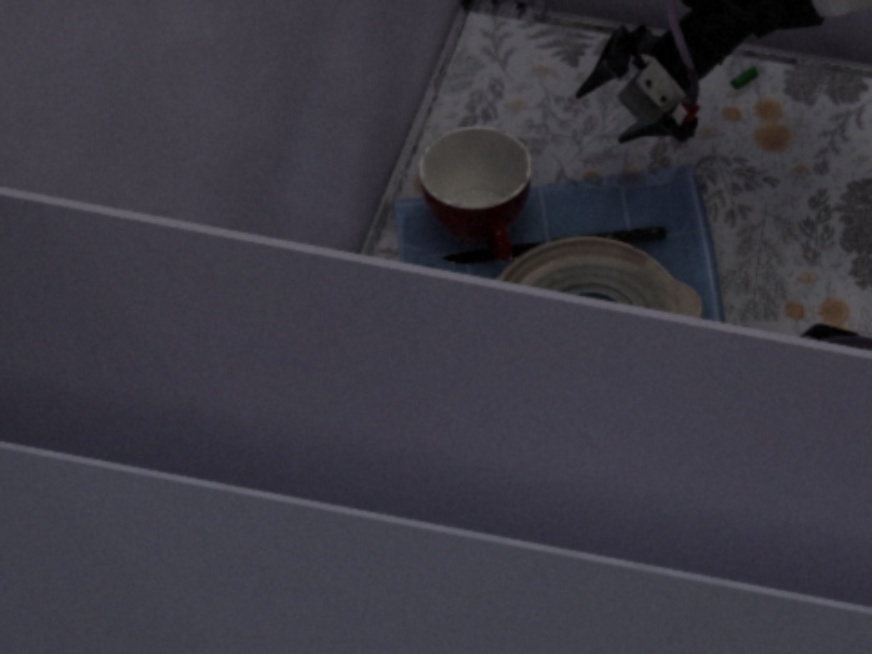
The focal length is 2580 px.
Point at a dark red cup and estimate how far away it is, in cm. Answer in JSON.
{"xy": [495, 169], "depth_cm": 260.7}
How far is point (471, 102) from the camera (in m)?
2.71
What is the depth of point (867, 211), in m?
2.61
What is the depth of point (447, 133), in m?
2.57
